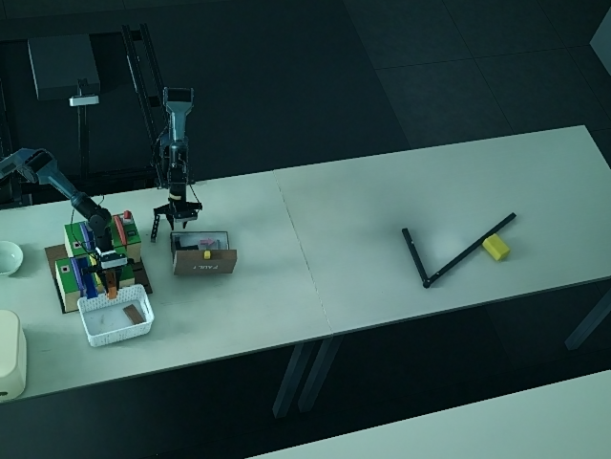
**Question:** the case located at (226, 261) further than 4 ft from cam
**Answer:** Yes.

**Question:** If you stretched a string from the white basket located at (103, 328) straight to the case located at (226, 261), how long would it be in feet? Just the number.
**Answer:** 1.5

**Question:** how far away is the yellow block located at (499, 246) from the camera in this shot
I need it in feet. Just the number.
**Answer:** 11.4

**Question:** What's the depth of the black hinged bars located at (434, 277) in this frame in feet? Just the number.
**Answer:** 11.1

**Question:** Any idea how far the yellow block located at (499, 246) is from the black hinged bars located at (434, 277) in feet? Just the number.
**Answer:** 1.0

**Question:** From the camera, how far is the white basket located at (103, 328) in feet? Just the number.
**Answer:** 10.0

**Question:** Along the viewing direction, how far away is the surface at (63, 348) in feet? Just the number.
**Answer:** 9.8

